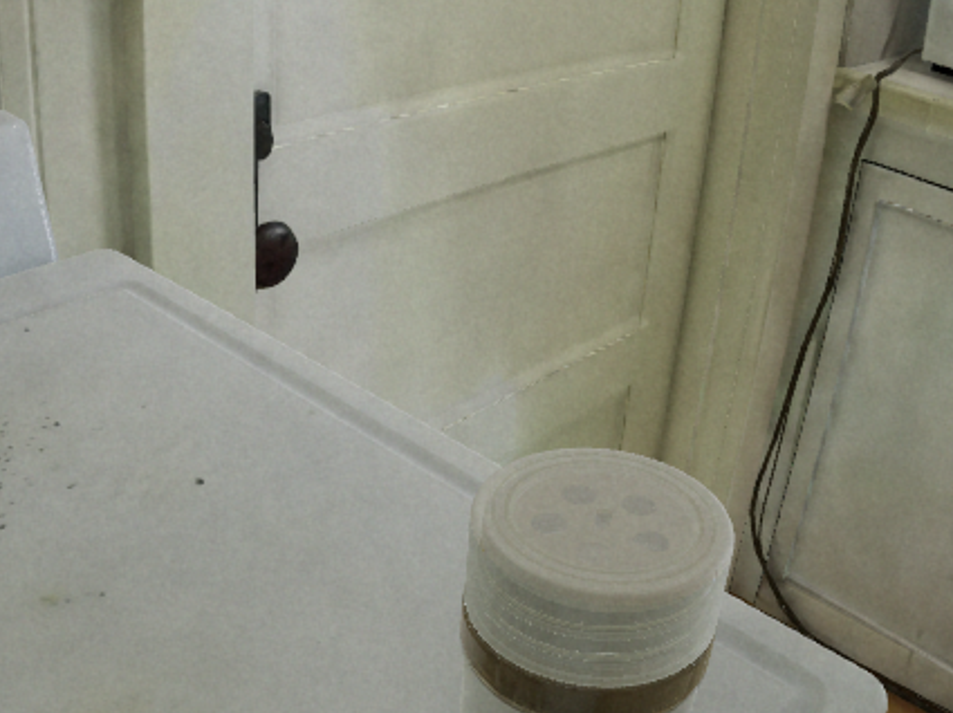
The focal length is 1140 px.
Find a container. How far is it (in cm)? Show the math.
Location: (613, 570)
Endpoints: (466, 555), (726, 579)
Size in pixels = √((726 − 466)² + (579 − 555)²) = 261 px
Actual size ≈ 4.1 cm
Depth = focal length × actual size / size in pixels = 1140 × 4.1 / 261 = 17.9 cm
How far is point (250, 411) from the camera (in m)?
0.429
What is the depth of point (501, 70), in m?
1.116
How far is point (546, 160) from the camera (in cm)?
121.5
